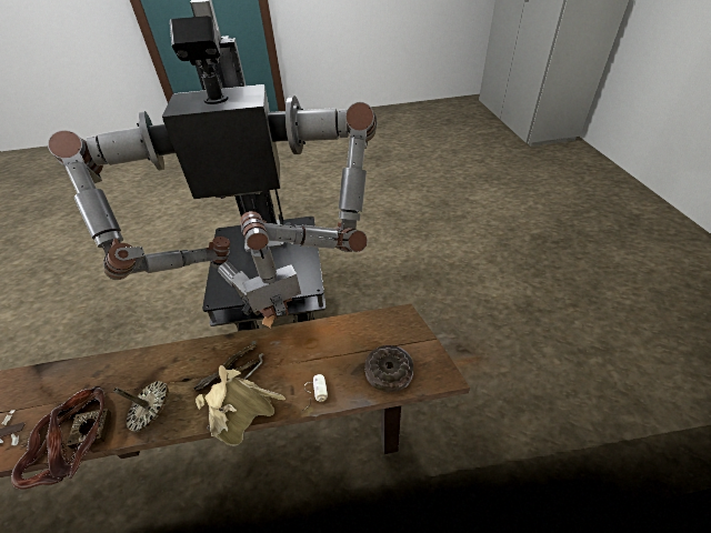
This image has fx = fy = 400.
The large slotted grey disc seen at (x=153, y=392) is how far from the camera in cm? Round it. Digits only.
111
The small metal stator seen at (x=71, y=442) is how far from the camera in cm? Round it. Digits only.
105
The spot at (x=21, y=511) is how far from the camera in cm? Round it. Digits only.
138
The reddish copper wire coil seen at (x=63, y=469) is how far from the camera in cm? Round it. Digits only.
99
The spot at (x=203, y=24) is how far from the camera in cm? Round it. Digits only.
101
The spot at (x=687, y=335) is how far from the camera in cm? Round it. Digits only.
178
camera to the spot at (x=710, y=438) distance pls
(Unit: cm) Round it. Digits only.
145
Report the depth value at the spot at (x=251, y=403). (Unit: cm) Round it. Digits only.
105
